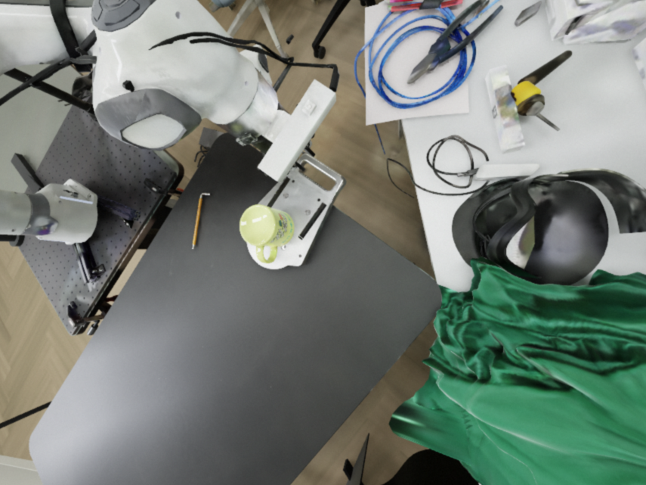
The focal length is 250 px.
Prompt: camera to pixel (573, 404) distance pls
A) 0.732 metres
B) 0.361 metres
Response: B) 0.361 metres

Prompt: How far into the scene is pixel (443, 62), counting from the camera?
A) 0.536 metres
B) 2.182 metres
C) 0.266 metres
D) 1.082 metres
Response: A) 0.536 metres

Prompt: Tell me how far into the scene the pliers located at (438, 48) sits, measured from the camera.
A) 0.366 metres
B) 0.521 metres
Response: B) 0.521 metres

